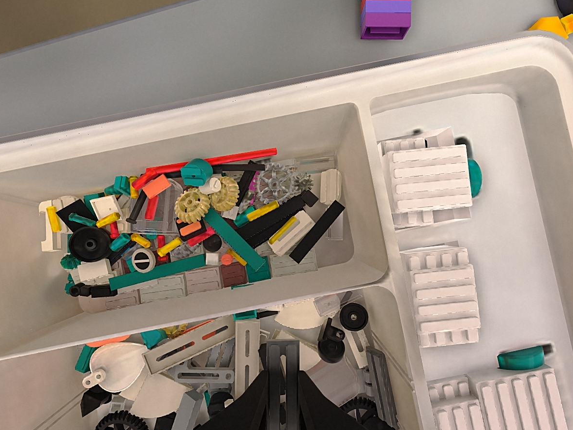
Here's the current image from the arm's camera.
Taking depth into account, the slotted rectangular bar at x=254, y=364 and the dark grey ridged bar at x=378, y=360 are 3.2in apart.
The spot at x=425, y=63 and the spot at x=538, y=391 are 6.7in apart.
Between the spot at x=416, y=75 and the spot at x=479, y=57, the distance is 1.2in.
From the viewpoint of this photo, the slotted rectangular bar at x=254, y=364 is 8.1in away.
